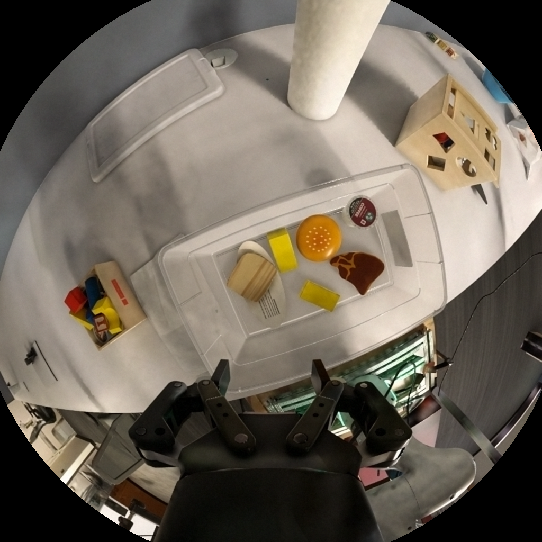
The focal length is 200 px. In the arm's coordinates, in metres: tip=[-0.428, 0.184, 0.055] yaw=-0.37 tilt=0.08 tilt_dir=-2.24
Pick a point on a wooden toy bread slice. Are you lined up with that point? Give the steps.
Wooden toy bread slice: at (241, 281)
Going straight down, the gripper lands at: (273, 308)
Error right in the picture ≈ -0.048 m
Error up in the picture ≈ 0.046 m
Picture right, in the arm's axes = (cos(yaw), sin(yaw)) = (cos(-0.37), sin(-0.37)) = (0.932, -0.362)
Picture up, in the arm's axes = (-sin(yaw), cos(yaw)) = (0.362, 0.932)
Move = error right · picture right + error up · picture up = -0.048 · (0.932, -0.362) + 0.046 · (0.362, 0.932) = (-0.028, 0.060) m
New position = tip + move = (-0.428, 0.184) + (-0.028, 0.060) = (-0.456, 0.244) m
Length of the move = √((-0.028)² + 0.060²) = 0.066 m
Lined up (within 0.02 m)? 0.066 ≥ 0.02, so no
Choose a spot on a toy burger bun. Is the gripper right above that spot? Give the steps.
Toy burger bun: at (324, 240)
Going straight down, the gripper lands at: (273, 308)
Error right in the picture ≈ 0.075 m
Error up in the picture ≈ 0.108 m
Picture right, in the arm's axes = (cos(yaw), sin(yaw)) = (cos(-0.37), sin(-0.37)) = (0.932, -0.362)
Picture up, in the arm's axes = (-sin(yaw), cos(yaw)) = (0.362, 0.932)
Move = error right · picture right + error up · picture up = 0.075 · (0.932, -0.362) + 0.108 · (0.362, 0.932) = (0.109, 0.074) m
New position = tip + move = (-0.428, 0.184) + (0.109, 0.074) = (-0.319, 0.258) m
Length of the move = √(0.109² + 0.074²) = 0.132 m
Lined up (within 0.02 m)? 0.132 ≥ 0.02, so no
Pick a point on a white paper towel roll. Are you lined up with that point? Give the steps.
White paper towel roll: at (329, 70)
Going straight down, the gripper lands at: (273, 308)
Error right in the picture ≈ 0.071 m
Error up in the picture ≈ 0.323 m
Picture right, in the arm's axes = (cos(yaw), sin(yaw)) = (cos(-0.37), sin(-0.37)) = (0.932, -0.362)
Picture up, in the arm's axes = (-sin(yaw), cos(yaw)) = (0.362, 0.932)
Move = error right · picture right + error up · picture up = 0.071 · (0.932, -0.362) + 0.323 · (0.362, 0.932) = (0.183, 0.275) m
New position = tip + move = (-0.428, 0.184) + (0.183, 0.275) = (-0.245, 0.459) m
Length of the move = √(0.183² + 0.275²) = 0.330 m
Lined up (within 0.02 m)? 0.330 ≥ 0.02, so no
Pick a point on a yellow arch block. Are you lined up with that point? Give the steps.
Yellow arch block: at (117, 323)
Going straight down, the gripper lands at: (273, 308)
Error right in the picture ≈ -0.274 m
Error up in the picture ≈ -0.026 m
Picture right, in the arm's axes = (cos(yaw), sin(yaw)) = (cos(-0.37), sin(-0.37)) = (0.932, -0.362)
Picture up, in the arm's axes = (-sin(yaw), cos(yaw)) = (0.362, 0.932)
Move = error right · picture right + error up · picture up = -0.274 · (0.932, -0.362) + (-0.026) · (0.362, 0.932) = (-0.265, 0.075) m
New position = tip + move = (-0.428, 0.184) + (-0.265, 0.075) = (-0.693, 0.259) m
Length of the move = √((-0.265)² + 0.075²) = 0.275 m
Lined up (within 0.02 m)? 0.275 ≥ 0.02, so no
